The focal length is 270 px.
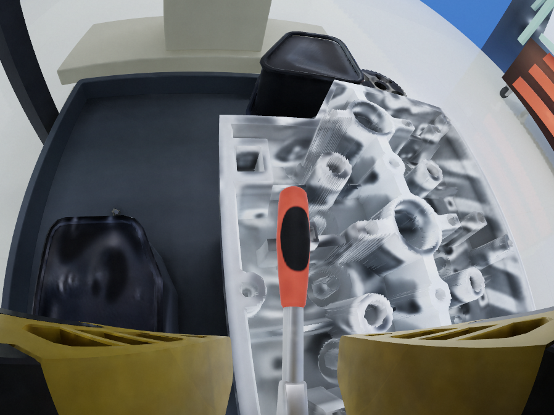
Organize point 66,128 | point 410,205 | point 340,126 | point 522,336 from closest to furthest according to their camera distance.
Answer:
point 522,336, point 410,205, point 340,126, point 66,128

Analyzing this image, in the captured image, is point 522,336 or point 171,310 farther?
point 171,310

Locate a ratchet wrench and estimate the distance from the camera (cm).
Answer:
[290, 272], 10.3 cm

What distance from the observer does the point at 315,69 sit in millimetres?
281

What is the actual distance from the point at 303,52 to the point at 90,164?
0.332 meters

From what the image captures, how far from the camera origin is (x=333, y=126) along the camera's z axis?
0.185 meters

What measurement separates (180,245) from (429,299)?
0.261 meters

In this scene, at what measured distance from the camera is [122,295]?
18.2 cm

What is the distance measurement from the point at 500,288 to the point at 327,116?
20.3cm

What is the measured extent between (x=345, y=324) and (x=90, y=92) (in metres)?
0.515

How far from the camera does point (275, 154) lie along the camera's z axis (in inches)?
7.26

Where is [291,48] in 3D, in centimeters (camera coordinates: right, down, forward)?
(1.8, -20.1, 29.8)

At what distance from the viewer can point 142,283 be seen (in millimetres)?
191

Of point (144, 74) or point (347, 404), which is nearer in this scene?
point (347, 404)

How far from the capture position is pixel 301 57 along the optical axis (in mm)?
290

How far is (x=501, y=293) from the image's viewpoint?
6.34 inches

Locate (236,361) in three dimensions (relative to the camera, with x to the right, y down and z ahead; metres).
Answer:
(-0.016, 0.061, 0.093)

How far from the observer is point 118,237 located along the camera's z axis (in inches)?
8.01
